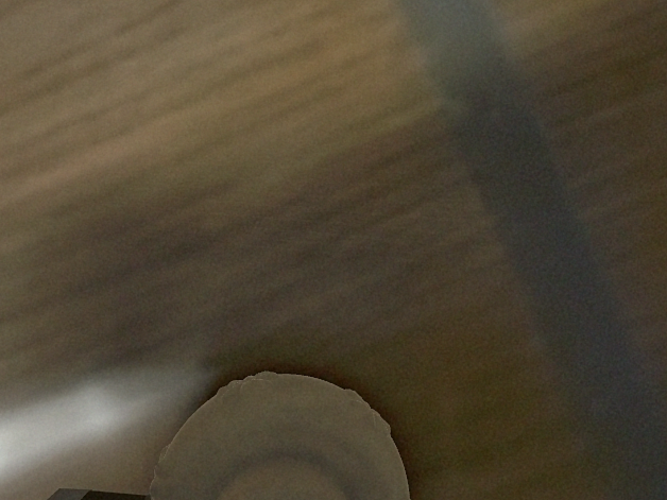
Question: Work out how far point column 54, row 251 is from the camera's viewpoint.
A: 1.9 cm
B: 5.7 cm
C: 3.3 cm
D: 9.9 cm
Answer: D

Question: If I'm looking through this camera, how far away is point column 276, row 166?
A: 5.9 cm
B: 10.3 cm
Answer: B

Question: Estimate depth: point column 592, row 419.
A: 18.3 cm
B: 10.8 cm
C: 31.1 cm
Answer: B

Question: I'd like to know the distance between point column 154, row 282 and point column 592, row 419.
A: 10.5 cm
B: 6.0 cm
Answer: A

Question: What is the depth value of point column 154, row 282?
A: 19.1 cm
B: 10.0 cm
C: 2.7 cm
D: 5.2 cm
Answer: B

